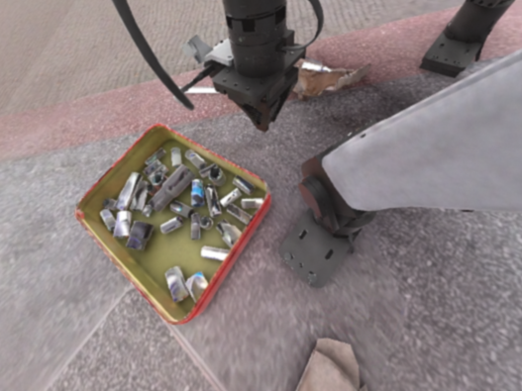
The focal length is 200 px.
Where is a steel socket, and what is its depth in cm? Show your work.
Pixel: (132, 184)
Endpoints: (119, 209), (137, 173)
Size in pixels = √((137 − 119)² + (209 − 173)²) = 40 px
Real size ≈ 7.5 cm
Depth = focal length × real size ÷ size in pixels = 200 × 7.5 ÷ 40 = 37.5 cm
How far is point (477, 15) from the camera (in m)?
0.349
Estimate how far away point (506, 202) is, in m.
0.073
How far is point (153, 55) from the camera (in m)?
0.106
